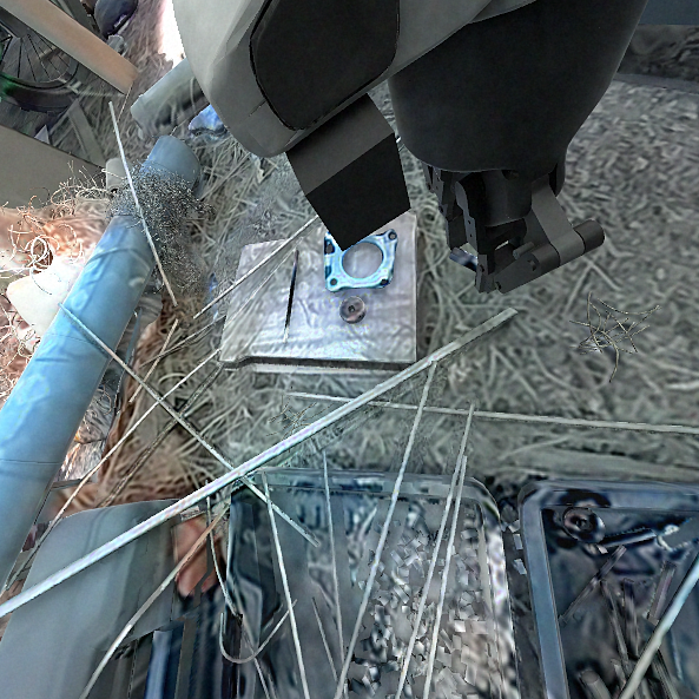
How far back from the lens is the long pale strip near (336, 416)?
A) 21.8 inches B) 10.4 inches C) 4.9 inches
B) 10.4 inches
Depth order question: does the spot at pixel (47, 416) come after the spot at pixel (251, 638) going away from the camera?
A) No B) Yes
B) Yes
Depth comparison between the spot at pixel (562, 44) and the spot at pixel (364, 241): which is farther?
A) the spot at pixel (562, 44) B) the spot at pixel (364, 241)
B) the spot at pixel (364, 241)
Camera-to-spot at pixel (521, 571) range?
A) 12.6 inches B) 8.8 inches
B) 8.8 inches
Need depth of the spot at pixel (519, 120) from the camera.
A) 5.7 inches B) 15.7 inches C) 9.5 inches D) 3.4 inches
D) 3.4 inches
